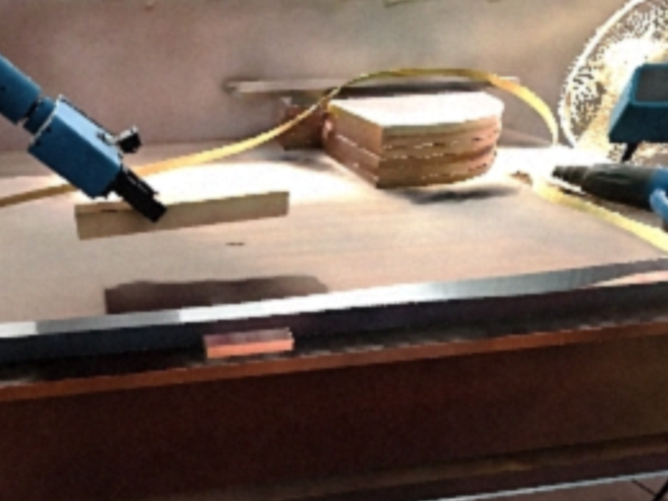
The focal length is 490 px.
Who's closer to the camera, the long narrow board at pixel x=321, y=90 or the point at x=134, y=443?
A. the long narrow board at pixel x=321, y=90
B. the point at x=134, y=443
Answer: B. the point at x=134, y=443
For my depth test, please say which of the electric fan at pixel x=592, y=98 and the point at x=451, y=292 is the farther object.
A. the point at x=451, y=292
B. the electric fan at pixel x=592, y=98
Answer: B. the electric fan at pixel x=592, y=98
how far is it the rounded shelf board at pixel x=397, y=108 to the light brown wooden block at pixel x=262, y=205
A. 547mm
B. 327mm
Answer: A. 547mm
